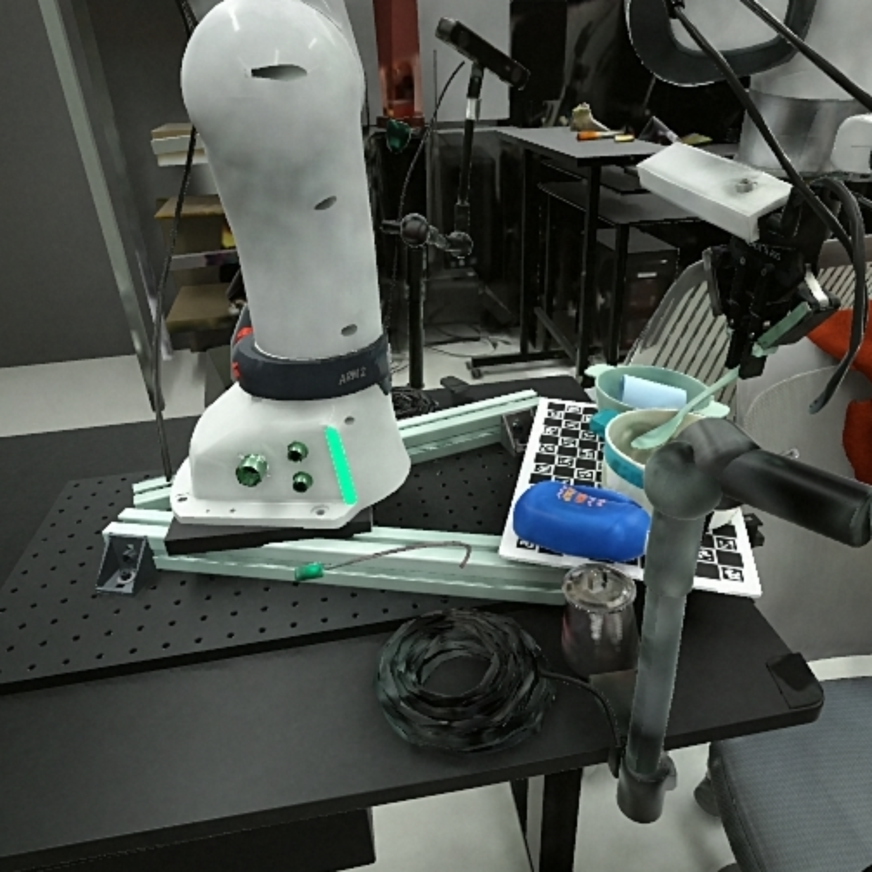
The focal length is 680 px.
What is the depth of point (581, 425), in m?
0.742
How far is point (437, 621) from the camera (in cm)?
54.1
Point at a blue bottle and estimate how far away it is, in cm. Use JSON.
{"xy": [602, 512], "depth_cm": 53.2}
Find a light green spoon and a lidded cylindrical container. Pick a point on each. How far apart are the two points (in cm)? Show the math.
Light green spoon: at (656, 441), depth ~ 62.5 cm
Lidded cylindrical container: at (612, 585), depth ~ 49.8 cm
Gap in the image plane ~ 12.5 cm
Depth gap = 62.5 - 49.8 = 12.7 cm
Straight-line distance = sqrt(gap in the image plane**2 + depth gap**2) = sqrt(12.5**2 + 12.7**2) = 17.8 cm
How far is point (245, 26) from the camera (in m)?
0.383
